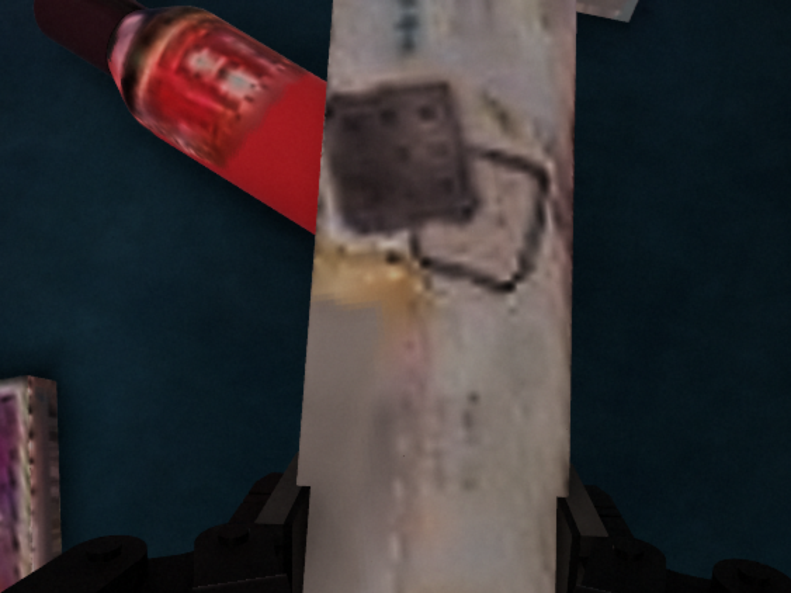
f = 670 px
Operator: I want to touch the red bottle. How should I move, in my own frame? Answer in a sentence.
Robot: Measured from the fingertips in the gripper frame, the red bottle lies 7.2 centimeters to the left, 10.4 centimeters up and 9.5 centimeters forward.
